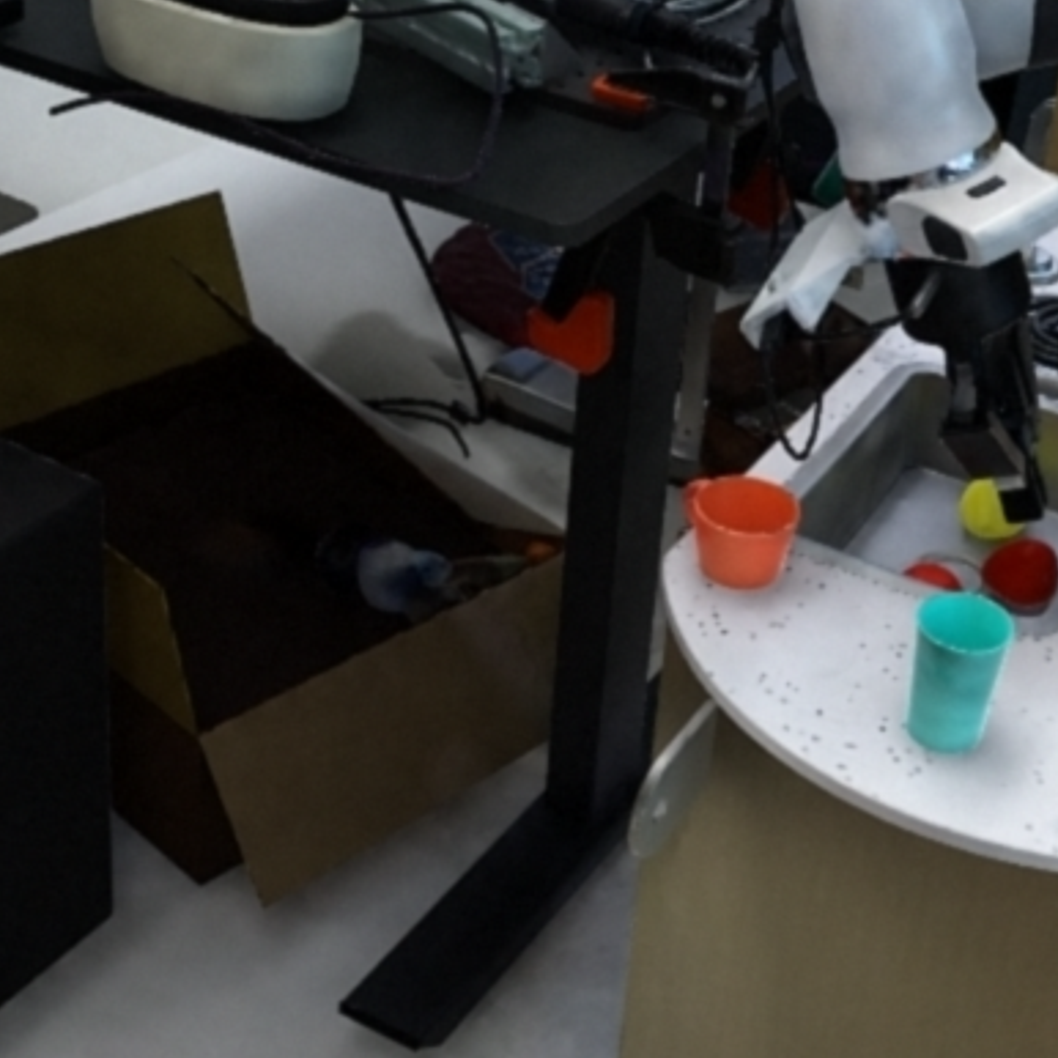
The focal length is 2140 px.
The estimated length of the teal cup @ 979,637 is 78 millimetres.
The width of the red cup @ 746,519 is 53 millimetres.
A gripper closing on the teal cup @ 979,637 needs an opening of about 41 millimetres.
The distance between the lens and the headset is 1253 millimetres.
